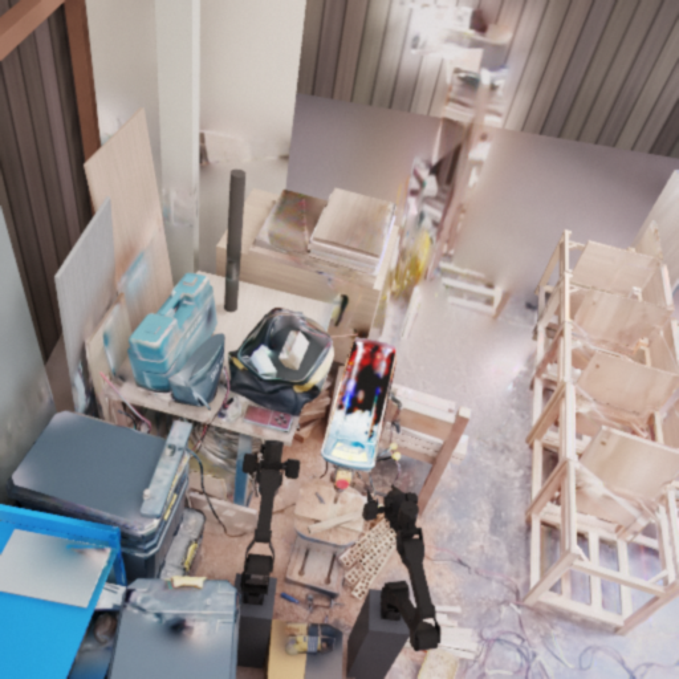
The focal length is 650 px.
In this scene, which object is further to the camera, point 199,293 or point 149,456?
point 199,293

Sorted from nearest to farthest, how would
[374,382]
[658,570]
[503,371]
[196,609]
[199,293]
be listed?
[196,609]
[374,382]
[199,293]
[658,570]
[503,371]

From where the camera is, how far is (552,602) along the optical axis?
272.4 cm

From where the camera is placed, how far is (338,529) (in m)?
2.39

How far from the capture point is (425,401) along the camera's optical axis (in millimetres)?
2958

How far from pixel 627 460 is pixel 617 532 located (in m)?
0.53

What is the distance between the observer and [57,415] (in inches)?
81.94

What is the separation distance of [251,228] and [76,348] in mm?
1138

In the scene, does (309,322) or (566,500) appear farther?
(566,500)

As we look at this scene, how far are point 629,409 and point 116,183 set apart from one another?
245.7cm

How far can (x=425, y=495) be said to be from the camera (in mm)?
2850

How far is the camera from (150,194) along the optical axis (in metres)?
2.50

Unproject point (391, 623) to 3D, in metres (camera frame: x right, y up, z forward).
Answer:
(0.174, -0.947, 2.160)

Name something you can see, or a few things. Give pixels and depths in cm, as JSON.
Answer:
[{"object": "teal tool case", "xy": [151, 346], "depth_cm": 215.8}, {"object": "paper", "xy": [37, 555], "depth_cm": 180.7}, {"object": "wooden furniture", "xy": [439, 411], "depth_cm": 253.4}]

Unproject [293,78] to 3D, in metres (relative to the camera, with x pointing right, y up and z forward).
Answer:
(-0.217, 1.234, 3.071)

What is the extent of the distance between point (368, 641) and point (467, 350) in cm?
201.4

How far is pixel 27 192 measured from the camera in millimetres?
2785

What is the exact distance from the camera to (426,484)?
9.182 ft
